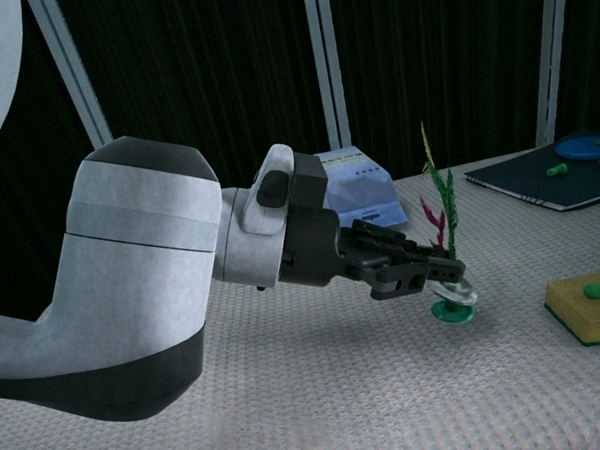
> farther from camera: the surface at (x=326, y=142) than the blue disc located at (x=583, y=150)?
Yes.
> Estimate how far the feathered shuttlecock toy located at (x=452, y=296) lies from the blue disc located at (x=583, y=150) in the physical scene. Spell it out.
Fifty-three centimetres.
> what is distance of the feathered shuttlecock toy located at (x=452, y=296) to the camera
Spell it out.
Thirty-six centimetres.
> the depth at the surface at (x=70, y=150)? Spell it out.
Ninety-five centimetres.
> Please report the distance between the lens and the surface at (x=13, y=203). Spell it out.
One hundred centimetres.
> Which one is more distant from the lens: the surface at (x=82, y=147) or the surface at (x=111, y=156)?
The surface at (x=82, y=147).
> Tell me how far it is between the surface at (x=13, y=203) and the surface at (x=326, y=142). Spell it out.
Eighty-three centimetres.
